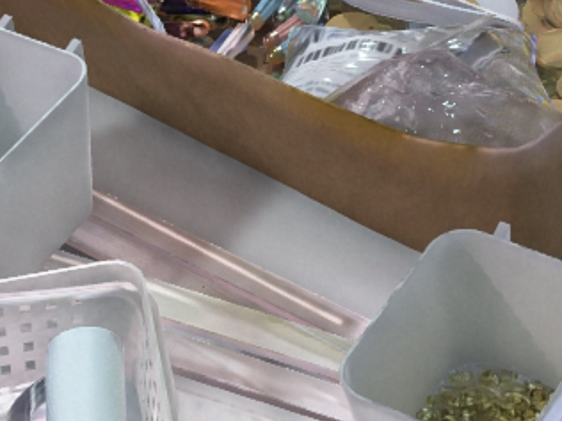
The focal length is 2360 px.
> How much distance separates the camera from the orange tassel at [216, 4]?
roughly 1.111 meters
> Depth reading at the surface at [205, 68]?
roughly 1.019 meters
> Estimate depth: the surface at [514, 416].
roughly 0.933 meters
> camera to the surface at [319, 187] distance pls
roughly 1.034 meters
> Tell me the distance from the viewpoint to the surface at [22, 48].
roughly 1.019 meters
